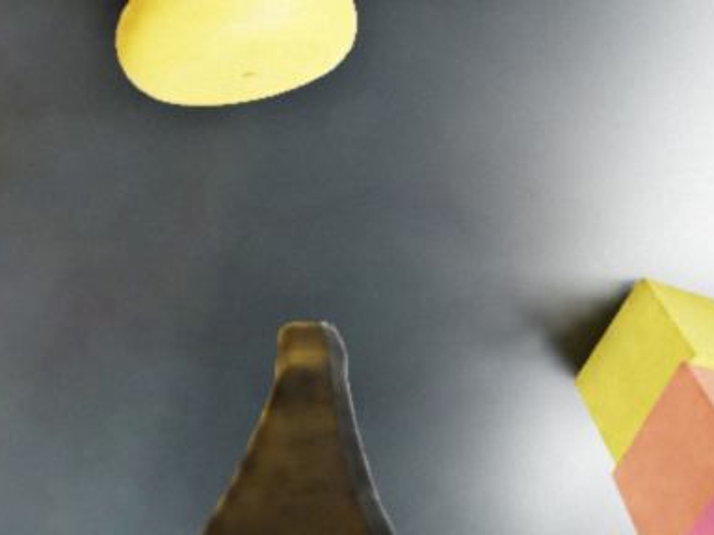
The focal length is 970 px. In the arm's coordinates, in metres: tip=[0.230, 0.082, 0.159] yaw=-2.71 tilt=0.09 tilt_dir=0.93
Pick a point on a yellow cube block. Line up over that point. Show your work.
Yellow cube block: pixel (690, 329)
Spot straight below the gripper: (440, 82)
Gap right in the image: about 0.059 m
Gap up in the image: about -0.052 m
Image right, in the arm's axes = (cos(yaw), sin(yaw)) = (cos(-2.71), sin(-2.71)) = (-0.908, -0.418)
Image up, in the arm's axes = (-sin(yaw), cos(yaw)) = (0.418, -0.908)
Move = gap right * image right + gap up * image up = 0.059 * (-0.908, -0.418) + (-0.052) * (0.418, -0.908) = (-0.075, 0.023) m
Target = tip + move = (0.230, 0.082) + (-0.075, 0.023) = (0.155, 0.105) m
Length of the move = sqrt((-0.075)^2 + 0.023^2) = 0.078 m
Already lined up (within 0.02 m)? 0.078 >= 0.02, so no
